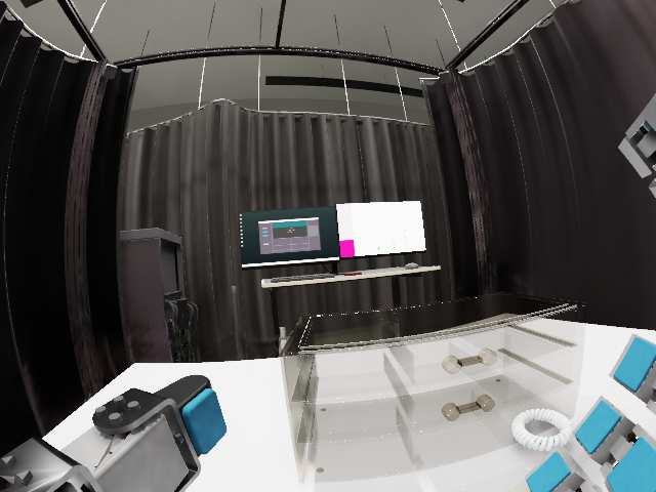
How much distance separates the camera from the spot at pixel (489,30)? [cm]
107.9

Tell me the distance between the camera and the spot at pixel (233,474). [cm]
16.7

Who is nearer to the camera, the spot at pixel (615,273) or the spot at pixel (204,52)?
spot at pixel (615,273)

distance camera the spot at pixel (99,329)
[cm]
114.6

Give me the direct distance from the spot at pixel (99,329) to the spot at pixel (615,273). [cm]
249.5

